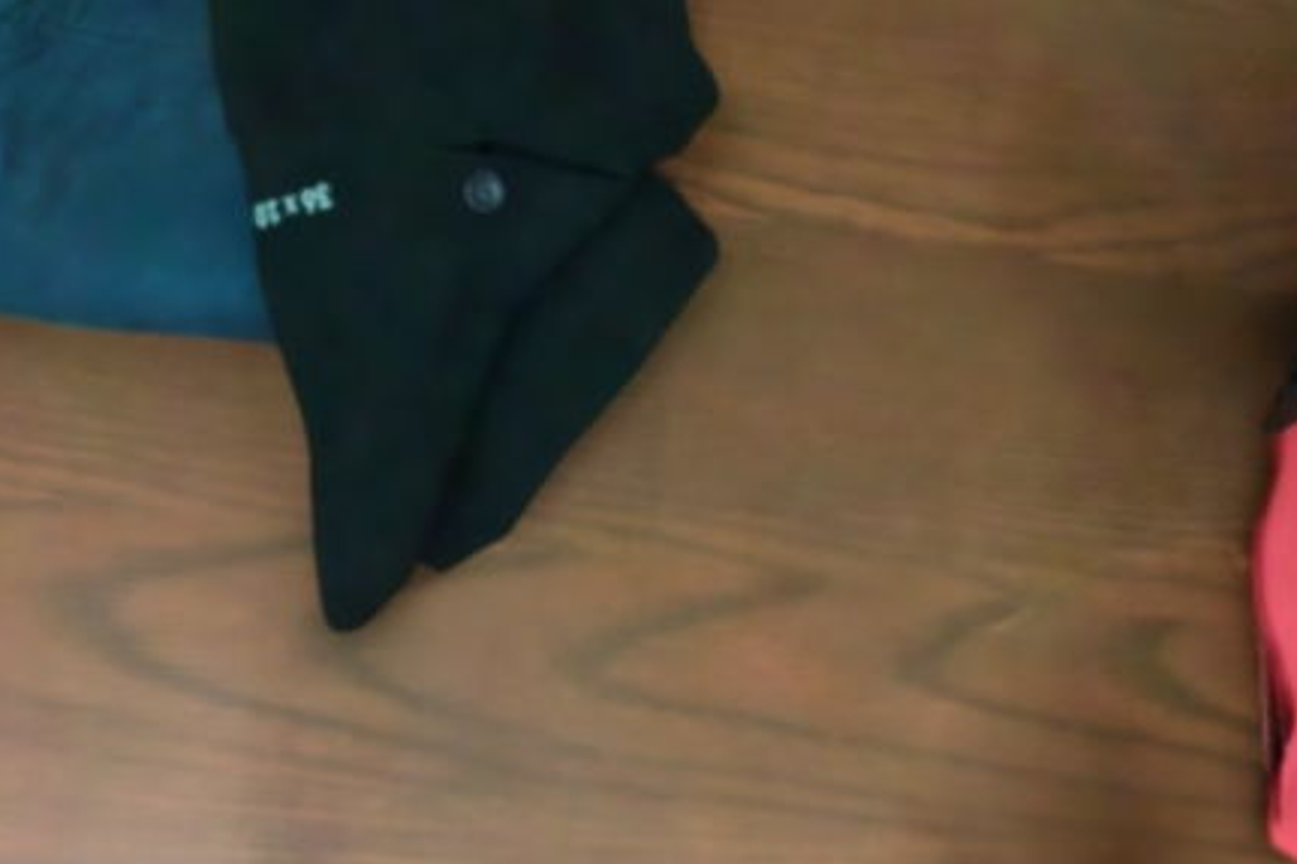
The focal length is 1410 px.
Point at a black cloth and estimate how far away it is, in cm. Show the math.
Location: (449, 194)
Edge pixels: (253, 230), (689, 142)
Apparent span = √((689 − 253)² + (230 − 142)²) = 445 px
Actual span ≈ 17.9 cm
Depth = focal length × actual span / apparent span = 1410 × 17.9 / 445 = 56.7 cm
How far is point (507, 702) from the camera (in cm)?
54.8
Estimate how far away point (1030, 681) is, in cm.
59.2
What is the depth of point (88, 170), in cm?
57.6
